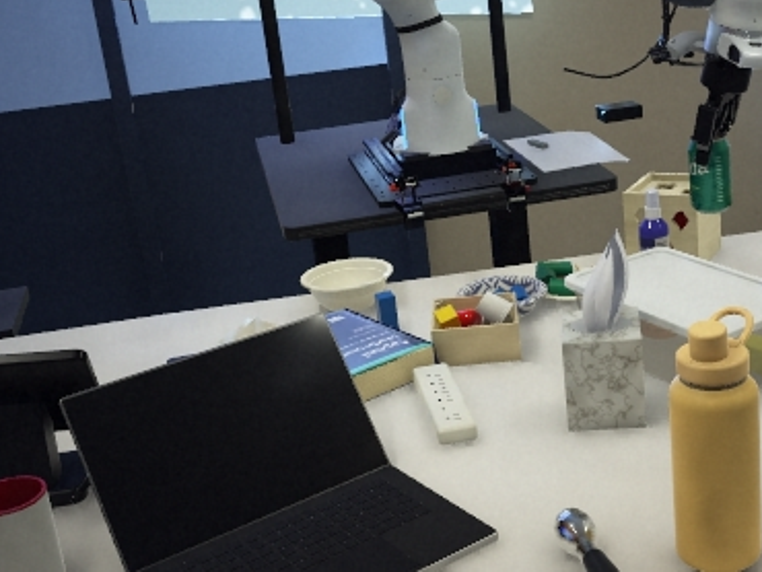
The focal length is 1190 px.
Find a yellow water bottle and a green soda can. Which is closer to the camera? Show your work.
Yellow water bottle: at (719, 402), depth ≈ 114.9 cm
Green soda can: at (709, 182), depth ≈ 188.4 cm
Compare the depths: 114.9 < 188.4
Closer: yellow water bottle
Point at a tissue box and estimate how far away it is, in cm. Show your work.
Position in the image: (604, 324)
Opposite edges: (597, 263), (607, 429)
Apparent size = sqrt((607 - 597)^2 + (429 - 263)^2) = 166 px
True size ≈ 21.5 cm
Depth = focal length * true size / apparent size = 1190 * 21.5 / 166 = 154.1 cm
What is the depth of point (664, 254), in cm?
183.1
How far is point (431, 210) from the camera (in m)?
2.14
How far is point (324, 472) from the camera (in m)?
1.44
